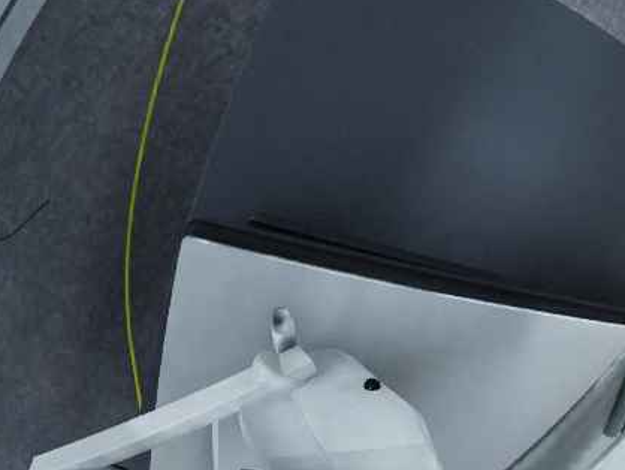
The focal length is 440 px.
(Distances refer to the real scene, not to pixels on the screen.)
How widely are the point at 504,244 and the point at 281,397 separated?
0.272 metres

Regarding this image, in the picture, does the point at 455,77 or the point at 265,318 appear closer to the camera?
the point at 265,318

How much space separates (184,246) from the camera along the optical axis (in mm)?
200

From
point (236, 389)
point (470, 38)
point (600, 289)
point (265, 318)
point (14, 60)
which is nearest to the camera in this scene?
point (236, 389)

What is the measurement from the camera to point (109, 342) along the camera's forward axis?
1.096m

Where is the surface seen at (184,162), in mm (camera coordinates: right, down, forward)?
(-320, -177, 1060)

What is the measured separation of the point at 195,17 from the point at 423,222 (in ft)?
3.141

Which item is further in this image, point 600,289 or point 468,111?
point 600,289

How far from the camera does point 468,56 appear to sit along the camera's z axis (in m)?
0.328

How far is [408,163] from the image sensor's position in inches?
13.17

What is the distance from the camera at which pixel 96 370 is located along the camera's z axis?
1102 millimetres

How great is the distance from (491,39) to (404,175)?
144 mm

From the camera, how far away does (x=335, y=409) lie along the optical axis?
0.432 feet

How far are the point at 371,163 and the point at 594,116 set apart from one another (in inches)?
8.83

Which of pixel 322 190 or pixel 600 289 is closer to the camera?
pixel 322 190

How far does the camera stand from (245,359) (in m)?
0.208

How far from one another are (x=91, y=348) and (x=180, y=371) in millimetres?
1070

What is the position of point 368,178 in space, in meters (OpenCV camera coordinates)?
(0.043, -0.043, 0.333)

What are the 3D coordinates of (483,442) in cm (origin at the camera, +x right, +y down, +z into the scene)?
(9.8, 12.3, 22.6)

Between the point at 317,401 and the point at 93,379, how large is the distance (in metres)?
1.205

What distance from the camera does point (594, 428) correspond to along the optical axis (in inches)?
6.07

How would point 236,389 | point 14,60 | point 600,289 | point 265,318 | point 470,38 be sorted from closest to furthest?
point 236,389 → point 265,318 → point 470,38 → point 600,289 → point 14,60

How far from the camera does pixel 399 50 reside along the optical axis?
324 mm
